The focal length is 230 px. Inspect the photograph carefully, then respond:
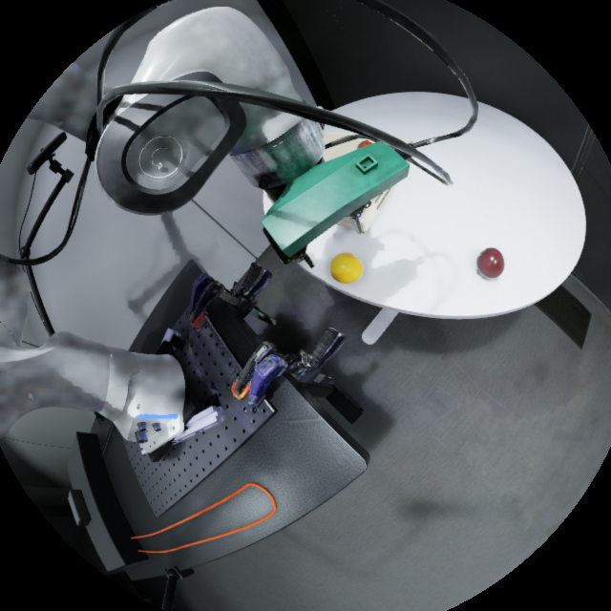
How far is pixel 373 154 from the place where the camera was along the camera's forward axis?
0.161 metres

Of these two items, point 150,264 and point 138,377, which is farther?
point 150,264

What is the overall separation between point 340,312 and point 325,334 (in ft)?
2.855

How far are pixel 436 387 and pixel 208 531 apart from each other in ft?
3.339

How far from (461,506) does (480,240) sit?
1177 millimetres

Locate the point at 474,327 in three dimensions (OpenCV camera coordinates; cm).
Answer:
(82.3, 10.9, 91.4)

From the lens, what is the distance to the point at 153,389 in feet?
0.954

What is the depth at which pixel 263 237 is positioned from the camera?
59.49 inches

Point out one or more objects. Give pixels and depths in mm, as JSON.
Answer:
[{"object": "dark red plum", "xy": [486, 265], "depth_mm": 298}, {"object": "orange yellow fruit", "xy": [350, 269], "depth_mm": 388}]

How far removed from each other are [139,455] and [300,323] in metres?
1.025

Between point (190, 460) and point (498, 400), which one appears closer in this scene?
point (190, 460)

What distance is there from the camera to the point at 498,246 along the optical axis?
0.329 metres

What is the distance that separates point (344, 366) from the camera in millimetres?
1115

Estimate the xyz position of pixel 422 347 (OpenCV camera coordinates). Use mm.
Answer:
(556, 198, 996)

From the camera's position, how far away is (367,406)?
1.001 meters

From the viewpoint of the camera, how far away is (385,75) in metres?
0.709

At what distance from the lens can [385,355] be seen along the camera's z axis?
3.460 feet

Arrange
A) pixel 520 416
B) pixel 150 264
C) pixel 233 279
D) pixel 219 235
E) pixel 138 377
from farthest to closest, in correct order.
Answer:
pixel 233 279 → pixel 219 235 → pixel 150 264 → pixel 520 416 → pixel 138 377
